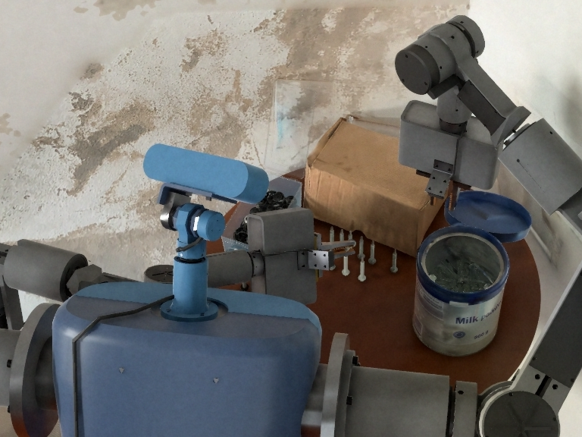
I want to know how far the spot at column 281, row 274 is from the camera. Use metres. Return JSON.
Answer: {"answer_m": 1.47}
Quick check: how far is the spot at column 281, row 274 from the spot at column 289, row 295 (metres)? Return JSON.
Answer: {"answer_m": 0.03}
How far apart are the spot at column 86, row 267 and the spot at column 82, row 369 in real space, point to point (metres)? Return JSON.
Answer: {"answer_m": 0.29}
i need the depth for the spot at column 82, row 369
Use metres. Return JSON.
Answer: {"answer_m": 1.18}
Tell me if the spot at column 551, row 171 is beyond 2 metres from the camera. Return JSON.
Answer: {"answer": false}
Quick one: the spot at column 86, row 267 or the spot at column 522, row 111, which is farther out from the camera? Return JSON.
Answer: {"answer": "spot at column 86, row 267"}
